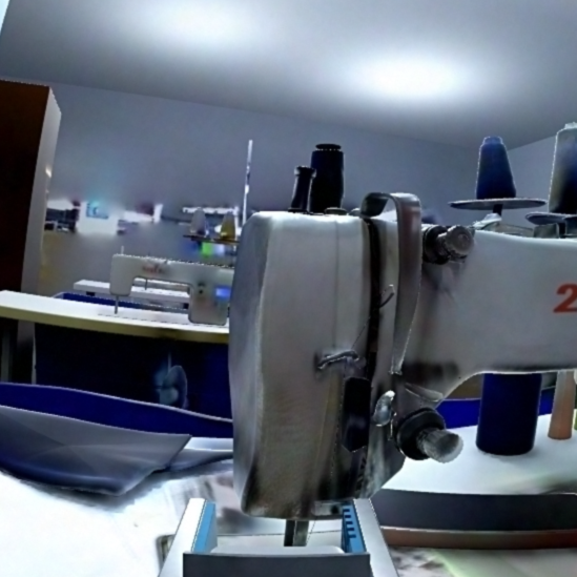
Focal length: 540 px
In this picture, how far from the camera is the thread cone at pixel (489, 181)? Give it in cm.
67.1
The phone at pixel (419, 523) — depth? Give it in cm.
35.6
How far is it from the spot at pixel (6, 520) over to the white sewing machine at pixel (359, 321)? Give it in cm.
27.3
